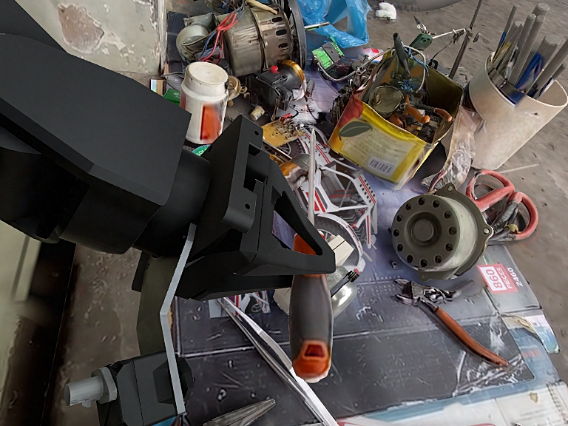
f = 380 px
The camera sees the grey round motor seen at (450, 242) at a depth of 35.5 cm.
In the real scene, the grey round motor seen at (450, 242) and the long narrow strip seen at (304, 390) are separated by 18.7 cm, point to point.
The range from the camera to the surface at (15, 199) is 15.9 cm.
